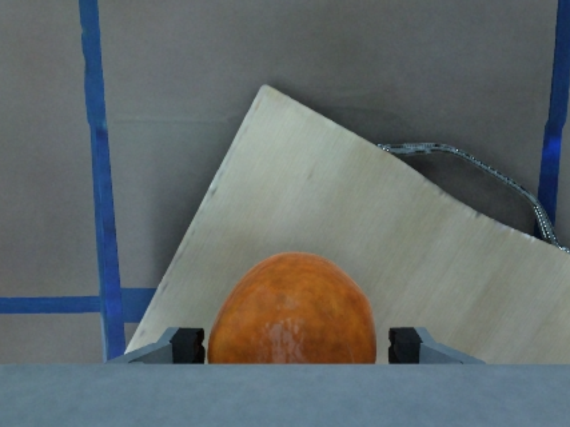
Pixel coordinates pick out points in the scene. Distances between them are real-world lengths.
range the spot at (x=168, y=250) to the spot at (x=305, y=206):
8.2 centimeters
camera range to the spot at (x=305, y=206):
20.9 centimeters
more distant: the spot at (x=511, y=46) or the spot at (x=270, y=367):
the spot at (x=511, y=46)
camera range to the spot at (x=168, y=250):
23.2 centimeters
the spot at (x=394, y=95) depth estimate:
21.5 centimeters
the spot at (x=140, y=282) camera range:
23.6 centimeters
